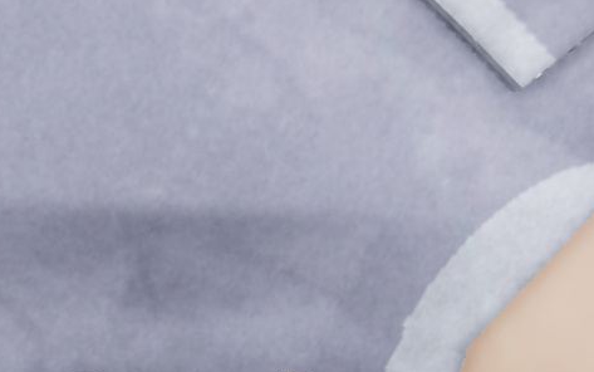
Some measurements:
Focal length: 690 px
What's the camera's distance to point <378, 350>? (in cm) ~24.4 centimetres
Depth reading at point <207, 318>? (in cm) ~23.6 centimetres
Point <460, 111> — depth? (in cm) ~23.2 centimetres
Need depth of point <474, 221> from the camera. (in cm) ~23.9 centimetres
